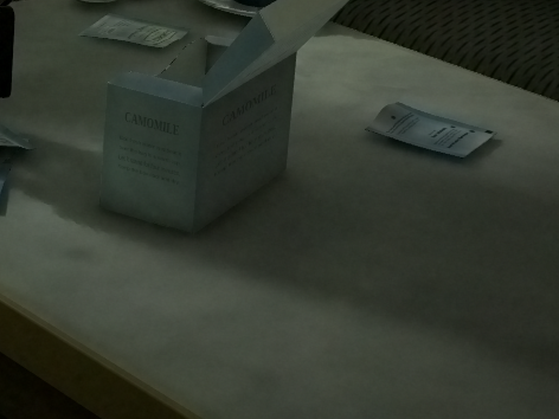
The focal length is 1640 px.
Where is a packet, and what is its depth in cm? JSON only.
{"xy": [463, 139], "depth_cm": 116.2}
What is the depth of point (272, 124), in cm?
105.7
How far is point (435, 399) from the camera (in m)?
0.817
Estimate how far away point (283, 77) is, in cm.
105.6
